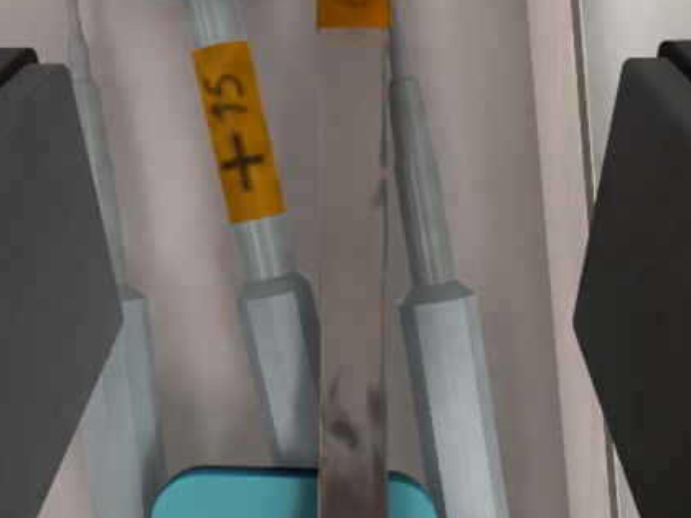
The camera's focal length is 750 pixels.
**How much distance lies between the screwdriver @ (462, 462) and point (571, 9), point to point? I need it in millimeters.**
60 millimetres

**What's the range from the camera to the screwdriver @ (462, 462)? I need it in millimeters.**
104 millimetres

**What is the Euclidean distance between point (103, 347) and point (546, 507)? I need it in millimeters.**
79 millimetres

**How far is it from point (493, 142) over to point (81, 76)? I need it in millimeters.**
61 millimetres

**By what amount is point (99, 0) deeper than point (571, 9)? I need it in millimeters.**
22 millimetres

